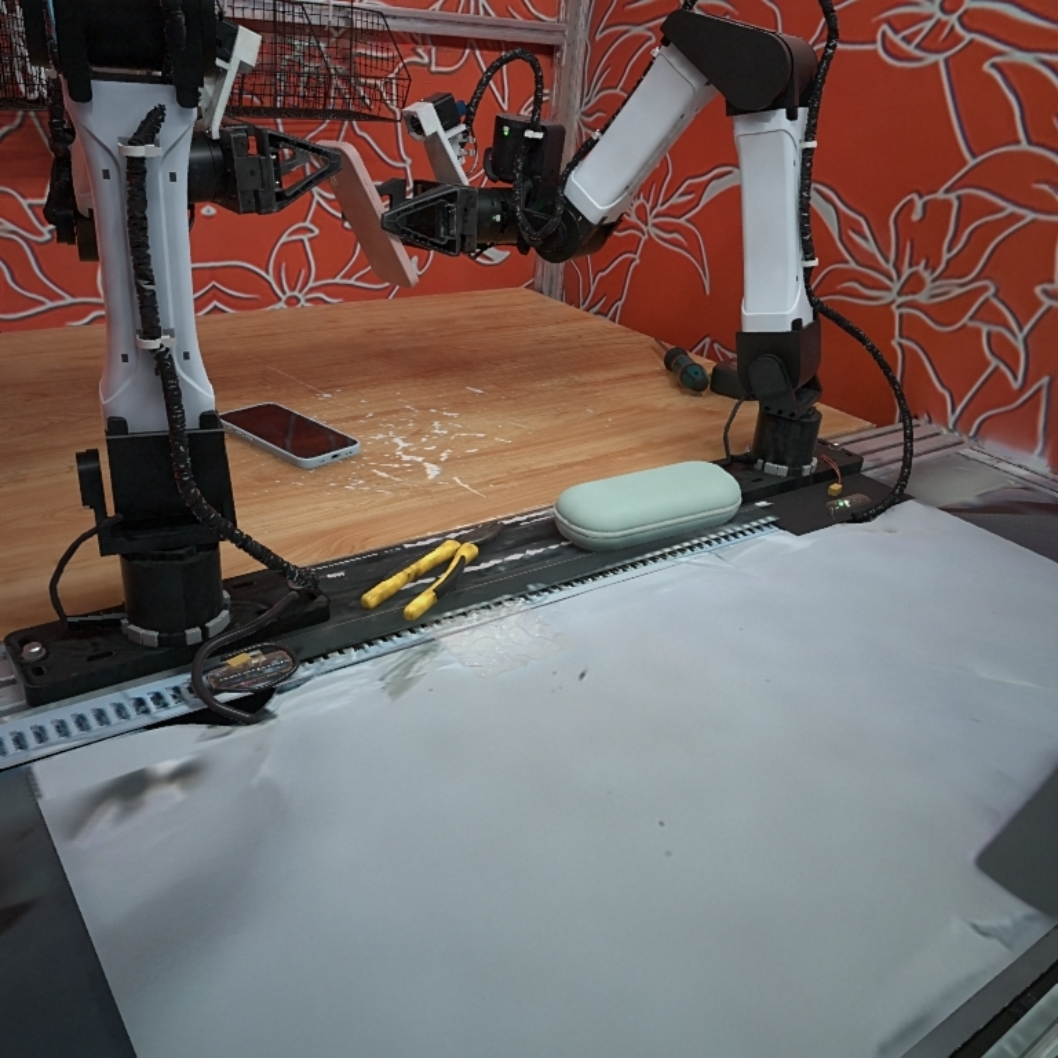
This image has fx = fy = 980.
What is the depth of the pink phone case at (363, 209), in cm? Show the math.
True span ≈ 15.2 cm
Edge pixels: (329, 140), (402, 286)
Span in the image = √((402 - 329)² + (286 - 140)²) = 163 px
Distance from the camera = focal length · true span / span in the image = 980 · 15.2 / 163 = 91.4 cm
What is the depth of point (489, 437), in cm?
103.8
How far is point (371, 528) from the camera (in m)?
0.830
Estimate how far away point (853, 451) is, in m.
1.094
